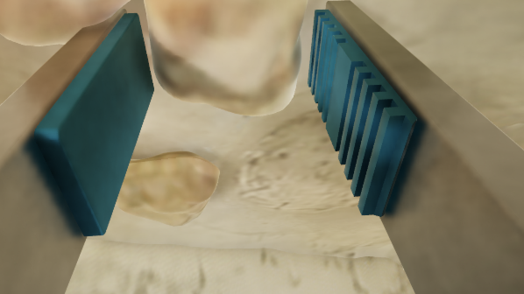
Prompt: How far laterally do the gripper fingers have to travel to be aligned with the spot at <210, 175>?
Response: 0.9 cm to the left

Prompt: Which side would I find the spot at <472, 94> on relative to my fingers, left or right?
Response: Right

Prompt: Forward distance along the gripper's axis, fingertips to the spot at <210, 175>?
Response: ~1.8 cm

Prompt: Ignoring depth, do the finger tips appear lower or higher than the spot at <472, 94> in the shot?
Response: Higher

